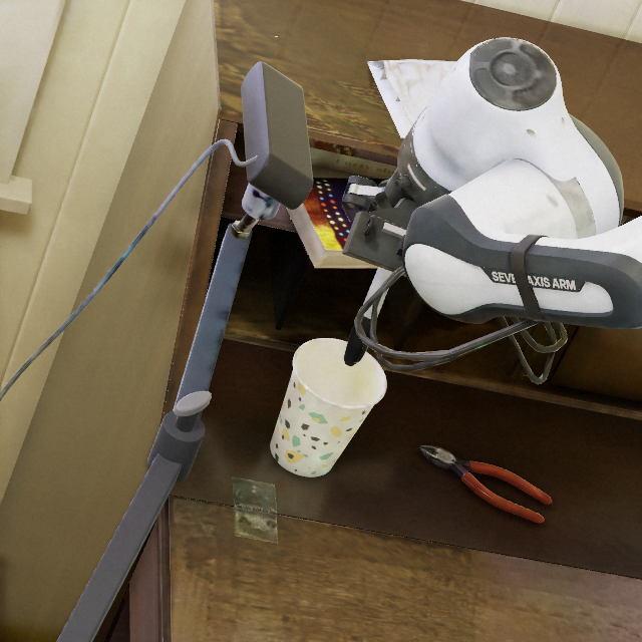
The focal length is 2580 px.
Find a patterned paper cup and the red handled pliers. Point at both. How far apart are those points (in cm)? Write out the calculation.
Patterned paper cup: at (310, 407), depth ~ 231.6 cm
Red handled pliers: at (446, 460), depth ~ 244.5 cm
Gap across the image ~ 14.0 cm
Depth gap = 244.5 - 231.6 = 12.9 cm
Distance = sqrt(gap across the image**2 + depth gap**2) = sqrt(14.0**2 + 12.9**2) = 19.0 cm
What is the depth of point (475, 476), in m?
2.455
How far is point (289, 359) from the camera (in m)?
2.491
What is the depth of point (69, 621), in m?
1.721
